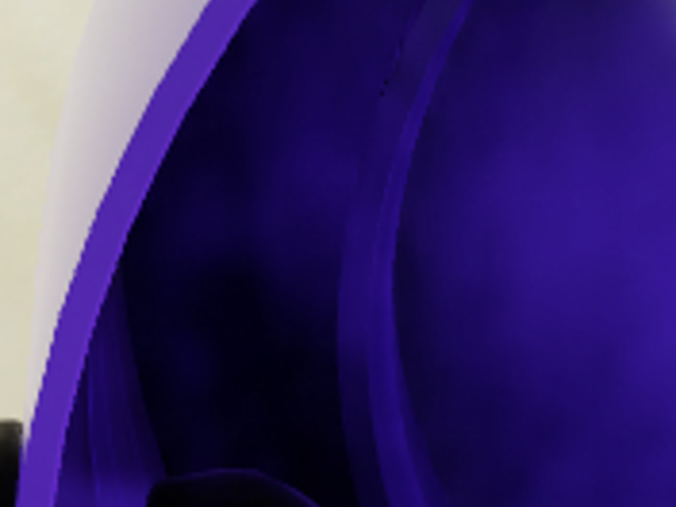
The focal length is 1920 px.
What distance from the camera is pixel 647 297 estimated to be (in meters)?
0.093

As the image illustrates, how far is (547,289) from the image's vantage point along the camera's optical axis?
0.309 ft

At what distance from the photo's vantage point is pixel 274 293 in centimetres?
9.6

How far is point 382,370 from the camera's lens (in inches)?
3.45

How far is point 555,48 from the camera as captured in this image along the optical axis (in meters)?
0.090

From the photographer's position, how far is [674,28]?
0.088 meters

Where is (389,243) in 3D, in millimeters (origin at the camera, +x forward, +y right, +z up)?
(86, 2, 0)

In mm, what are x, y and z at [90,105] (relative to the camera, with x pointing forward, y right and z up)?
(62, -8, 5)

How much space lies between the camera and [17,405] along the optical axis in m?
0.142

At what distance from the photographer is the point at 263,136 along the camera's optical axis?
9.4 cm

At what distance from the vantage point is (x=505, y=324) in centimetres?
9.5

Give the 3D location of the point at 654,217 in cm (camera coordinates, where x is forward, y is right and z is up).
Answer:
(9.2, 1.5, 0.2)
